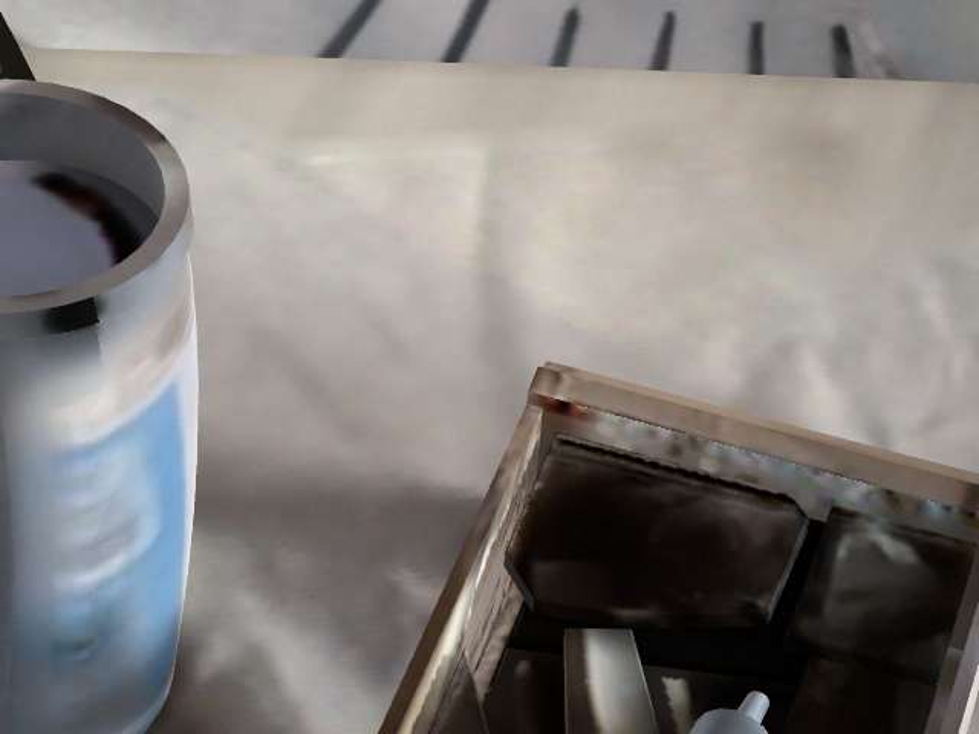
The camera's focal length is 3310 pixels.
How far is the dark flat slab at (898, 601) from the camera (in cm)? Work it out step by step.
Real size ≈ 2.8 cm
Edges: (806, 577), (957, 617)
Size in pixels = √((957 − 806)² + (617 − 577)²) = 156 px
Distance from the camera = focal length × real size / size in pixels = 3310 × 2.8 / 156 = 59.4 cm
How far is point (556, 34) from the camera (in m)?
1.258
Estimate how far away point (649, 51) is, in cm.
125.3
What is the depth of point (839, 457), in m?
0.607
